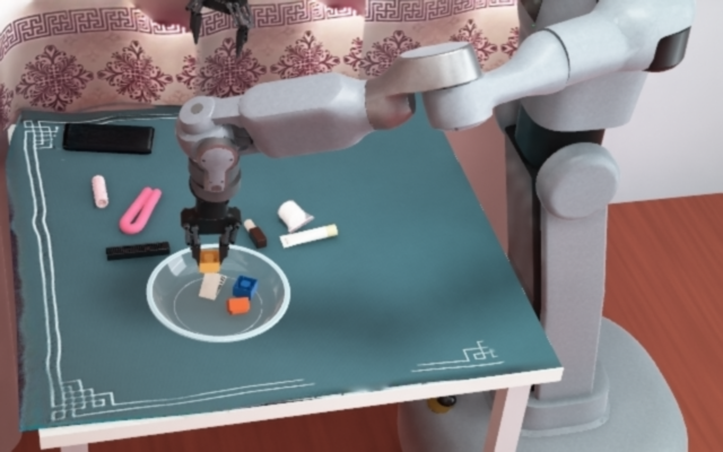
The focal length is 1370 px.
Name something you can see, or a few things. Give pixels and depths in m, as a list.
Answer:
- triangle block [216, 283]: 2.238 m
- black ribbed bar [127, 250]: 2.307 m
- black smartphone [93, 137]: 2.537 m
- blue building block [249, 286]: 2.237 m
- gauze roll [293, 216]: 2.374 m
- white cream tube [307, 235]: 2.364 m

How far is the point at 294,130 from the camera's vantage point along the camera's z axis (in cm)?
188.2

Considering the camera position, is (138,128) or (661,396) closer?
(138,128)

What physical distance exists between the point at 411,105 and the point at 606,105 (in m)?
0.50

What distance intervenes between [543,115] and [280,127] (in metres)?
0.55

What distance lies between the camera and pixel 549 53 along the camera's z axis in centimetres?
186.7

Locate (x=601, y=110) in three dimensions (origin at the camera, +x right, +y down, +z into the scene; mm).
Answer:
(394, -190, 2240)

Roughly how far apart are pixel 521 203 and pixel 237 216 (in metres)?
0.58

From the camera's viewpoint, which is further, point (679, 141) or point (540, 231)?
point (679, 141)

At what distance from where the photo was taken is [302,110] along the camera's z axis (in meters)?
1.85

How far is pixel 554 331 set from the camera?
100.25 inches

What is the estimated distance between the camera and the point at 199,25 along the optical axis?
249.4cm

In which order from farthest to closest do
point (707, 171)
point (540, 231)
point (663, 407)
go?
1. point (707, 171)
2. point (663, 407)
3. point (540, 231)

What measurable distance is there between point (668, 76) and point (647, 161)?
0.27 meters

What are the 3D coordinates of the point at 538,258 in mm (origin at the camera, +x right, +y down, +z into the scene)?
(317, 58, 2447)

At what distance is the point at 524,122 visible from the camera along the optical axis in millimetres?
2336

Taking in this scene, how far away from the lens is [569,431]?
8.890ft

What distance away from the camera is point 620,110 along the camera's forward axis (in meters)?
2.25
